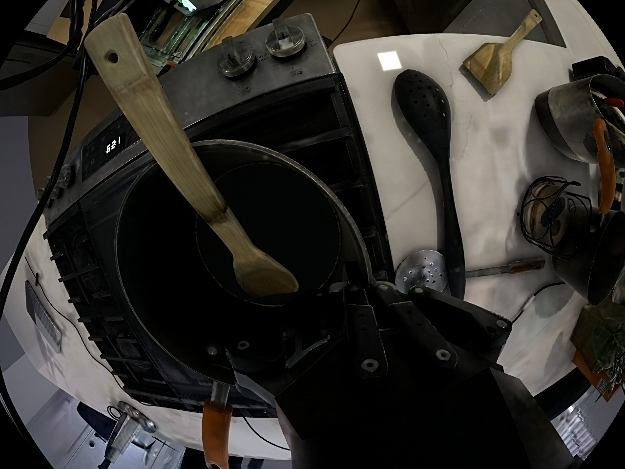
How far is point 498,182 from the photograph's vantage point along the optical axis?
27.9 centimetres

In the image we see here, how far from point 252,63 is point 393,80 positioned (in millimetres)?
184

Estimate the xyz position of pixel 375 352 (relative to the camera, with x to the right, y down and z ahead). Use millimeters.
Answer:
(20, 38, 70)

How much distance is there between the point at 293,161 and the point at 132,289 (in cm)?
16.9

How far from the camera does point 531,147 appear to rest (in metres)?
0.256

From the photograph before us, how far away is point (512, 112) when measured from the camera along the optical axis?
246 millimetres

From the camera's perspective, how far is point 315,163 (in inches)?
12.49

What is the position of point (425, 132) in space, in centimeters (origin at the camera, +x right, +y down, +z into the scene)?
(13.2, -11.9, 24.7)

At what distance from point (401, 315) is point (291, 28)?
0.337 meters

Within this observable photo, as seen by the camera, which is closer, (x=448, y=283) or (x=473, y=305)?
(x=473, y=305)

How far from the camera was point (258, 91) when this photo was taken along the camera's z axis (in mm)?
267

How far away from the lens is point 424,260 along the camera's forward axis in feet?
1.038

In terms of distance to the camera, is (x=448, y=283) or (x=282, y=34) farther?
(x=448, y=283)

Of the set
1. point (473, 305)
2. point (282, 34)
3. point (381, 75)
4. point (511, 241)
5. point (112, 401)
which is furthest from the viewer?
point (112, 401)

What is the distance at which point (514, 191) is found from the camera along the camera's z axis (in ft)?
0.915

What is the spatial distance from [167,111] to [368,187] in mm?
242

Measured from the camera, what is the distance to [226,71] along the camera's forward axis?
252mm

